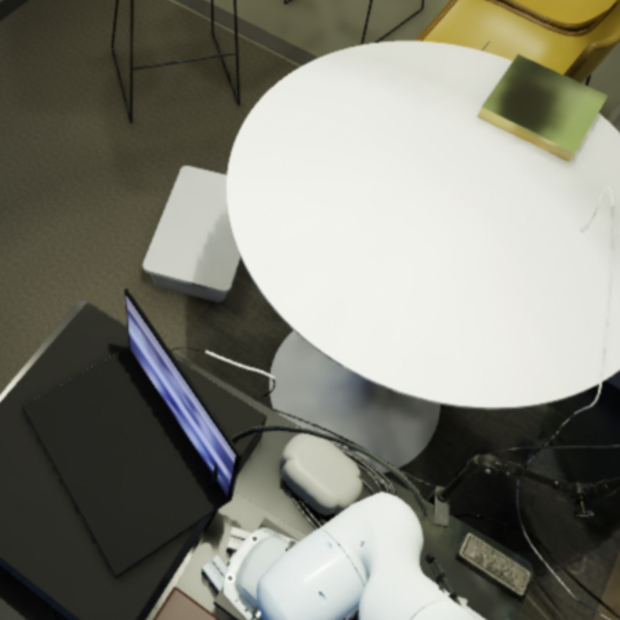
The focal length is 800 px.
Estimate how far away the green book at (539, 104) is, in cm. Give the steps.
Real span ≈ 21.7 cm
Endpoints: (497, 84), (589, 129)
Span in pixels = √((589 − 497)² + (129 − 84)²) = 102 px
Distance from the camera = focal length × real span ÷ span in pixels = 800 × 21.7 ÷ 102 = 170.2 cm
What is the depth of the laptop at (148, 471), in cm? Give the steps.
Real span ≈ 35.5 cm
Endpoints: (80, 373), (188, 529)
Span in pixels = √((188 − 80)² + (529 − 373)²) = 190 px
Distance from the camera = focal length × real span ÷ span in pixels = 800 × 35.5 ÷ 190 = 149.5 cm
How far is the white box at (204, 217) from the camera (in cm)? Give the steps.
Real span ≈ 45.2 cm
Endpoints: (182, 292), (218, 172)
Span in pixels = √((218 − 182)² + (292 − 172)²) = 125 px
Distance from the camera = focal length × real span ÷ span in pixels = 800 × 45.2 ÷ 125 = 289.3 cm
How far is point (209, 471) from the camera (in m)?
1.437
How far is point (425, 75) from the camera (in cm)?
184.8
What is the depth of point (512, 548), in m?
2.255
